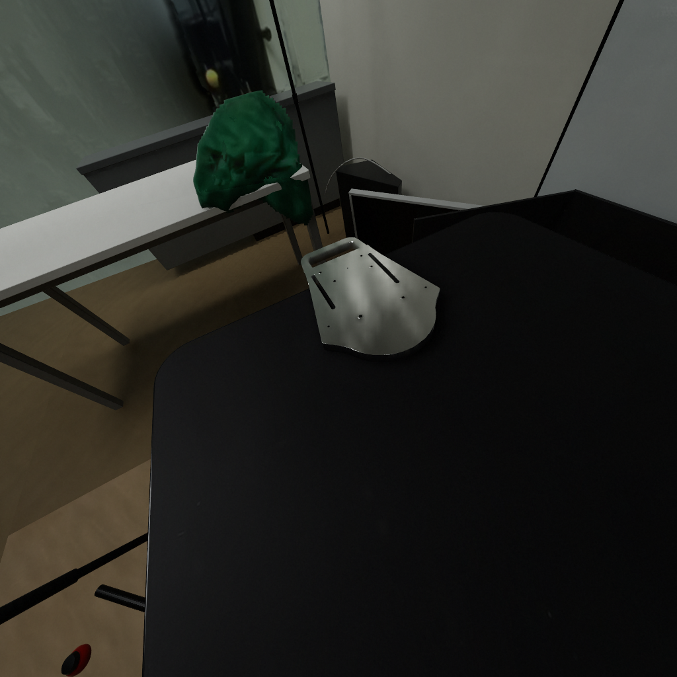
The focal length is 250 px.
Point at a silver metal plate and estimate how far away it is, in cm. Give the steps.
Position in the image: (371, 296)
Edges: (314, 314), (431, 283)
Size in the image = sqrt((431 - 314)**2 + (314 - 283)**2) = 121 px
Real size ~ 18.3 cm
Distance = focal length * real size / size in the image = 250 * 18.3 / 121 = 37.8 cm
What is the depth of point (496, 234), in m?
0.444
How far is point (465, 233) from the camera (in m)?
0.462
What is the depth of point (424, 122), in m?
1.142
